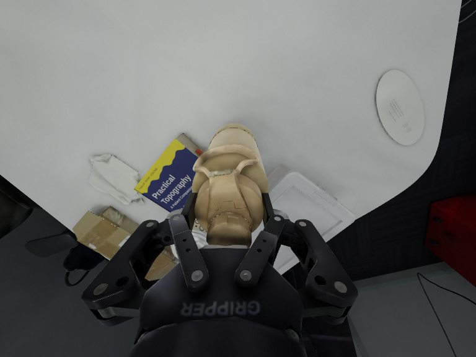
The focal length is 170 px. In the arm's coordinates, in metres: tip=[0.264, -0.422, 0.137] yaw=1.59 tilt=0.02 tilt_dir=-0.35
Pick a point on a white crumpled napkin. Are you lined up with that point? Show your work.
White crumpled napkin: pixel (116, 185)
Spot straight below the gripper: (234, 142)
Gap right in the image ≈ -0.322 m
Gap up in the image ≈ -0.128 m
Image right, in the arm's axes = (cos(yaw), sin(yaw)) = (cos(1.59), sin(1.59)) = (-0.019, 1.000)
Image up, in the arm's axes = (-sin(yaw), cos(yaw)) = (-1.000, -0.019)
Move = gap right × image right + gap up × image up = -0.322 × (-0.019, 1.000) + (-0.128) × (-1.000, -0.019) = (0.134, -0.320) m
Goal = tip + move = (0.264, -0.422) + (0.134, -0.320) = (0.398, -0.742) m
Length of the move = √(0.134² + (-0.320)²) = 0.347 m
Lined up (within 0.02 m)? 0.347 ≥ 0.02, so no
